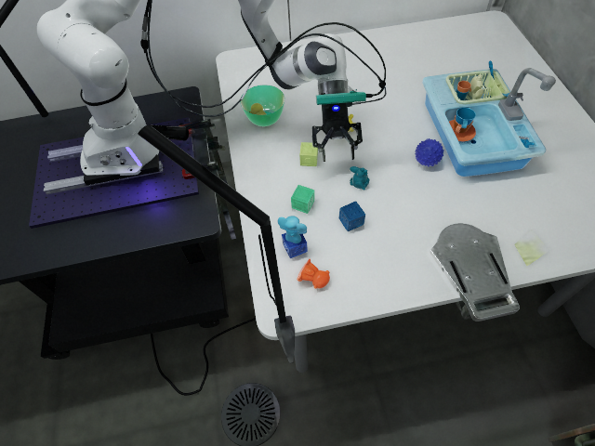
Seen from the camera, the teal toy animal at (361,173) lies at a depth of one hundred twenty-nine centimetres.
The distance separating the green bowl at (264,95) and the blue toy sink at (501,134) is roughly eighty centimetres.
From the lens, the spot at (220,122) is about two hundred five centimetres away.
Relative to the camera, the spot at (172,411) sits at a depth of one hundred sixty-one centimetres.
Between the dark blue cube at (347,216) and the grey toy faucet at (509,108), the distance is sixty-four centimetres.
